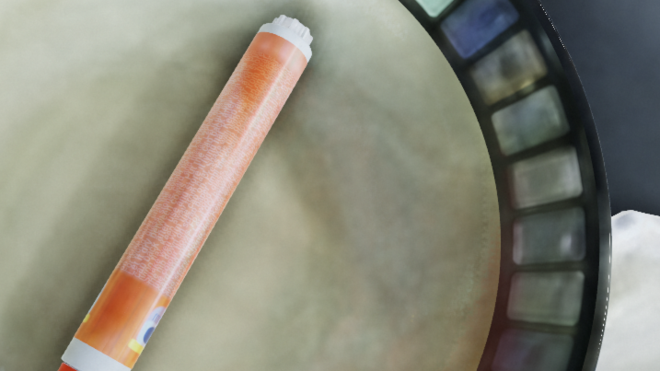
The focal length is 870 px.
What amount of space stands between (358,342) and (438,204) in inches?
1.66

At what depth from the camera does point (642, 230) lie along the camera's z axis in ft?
0.84

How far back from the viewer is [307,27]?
24.1cm

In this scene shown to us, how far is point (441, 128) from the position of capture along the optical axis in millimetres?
234

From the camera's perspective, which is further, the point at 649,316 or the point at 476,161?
the point at 649,316

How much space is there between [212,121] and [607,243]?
0.10 metres

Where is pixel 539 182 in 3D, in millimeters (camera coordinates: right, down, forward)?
(51, -1, 214)

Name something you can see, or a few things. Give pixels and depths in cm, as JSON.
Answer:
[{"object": "orange marker", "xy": [122, 328], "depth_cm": 20.3}]

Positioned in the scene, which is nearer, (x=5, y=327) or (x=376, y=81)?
(x=5, y=327)

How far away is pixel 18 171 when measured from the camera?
228 millimetres

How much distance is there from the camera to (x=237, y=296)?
0.23 meters

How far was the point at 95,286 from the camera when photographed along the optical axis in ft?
0.74

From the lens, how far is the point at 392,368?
0.23m

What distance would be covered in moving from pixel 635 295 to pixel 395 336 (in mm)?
77

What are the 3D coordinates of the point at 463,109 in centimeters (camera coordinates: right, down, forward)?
(3.5, -2.0, 22.9)

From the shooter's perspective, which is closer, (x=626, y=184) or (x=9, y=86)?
(x=9, y=86)

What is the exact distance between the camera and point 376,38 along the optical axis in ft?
0.78

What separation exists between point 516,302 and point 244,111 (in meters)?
0.08
